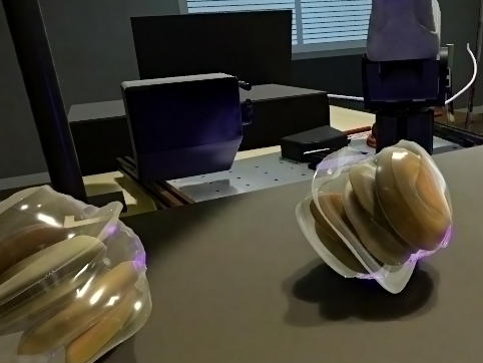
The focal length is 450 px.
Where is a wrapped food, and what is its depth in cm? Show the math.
Pixel: (360, 223)
Endpoints: (324, 261), (431, 157)
Span in the image = √((431 − 324)² + (261 − 157)²) = 149 px
Actual span ≈ 3.7 cm
Depth = focal length × actual span / span in the image = 450 × 3.7 / 149 = 11.2 cm
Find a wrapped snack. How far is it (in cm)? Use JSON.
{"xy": [81, 297], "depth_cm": 8.6}
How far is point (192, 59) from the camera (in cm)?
100.8
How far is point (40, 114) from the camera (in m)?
0.51
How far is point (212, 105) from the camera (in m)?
0.49
